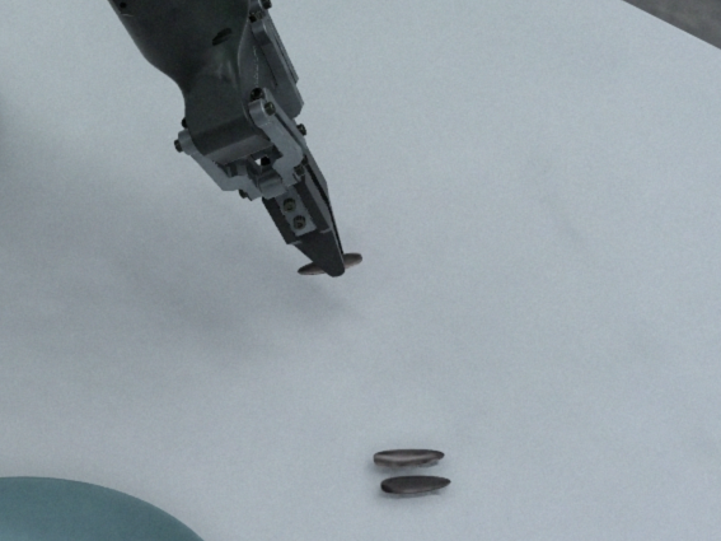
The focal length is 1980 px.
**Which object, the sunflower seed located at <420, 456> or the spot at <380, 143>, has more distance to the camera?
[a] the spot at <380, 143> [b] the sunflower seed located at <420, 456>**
a

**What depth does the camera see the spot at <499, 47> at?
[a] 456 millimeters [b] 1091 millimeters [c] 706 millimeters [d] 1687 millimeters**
b

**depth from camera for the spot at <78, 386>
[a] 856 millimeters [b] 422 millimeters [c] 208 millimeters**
a

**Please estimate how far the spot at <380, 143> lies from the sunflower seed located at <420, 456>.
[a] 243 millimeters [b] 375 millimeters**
a

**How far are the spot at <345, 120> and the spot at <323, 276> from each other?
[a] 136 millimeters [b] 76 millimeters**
a

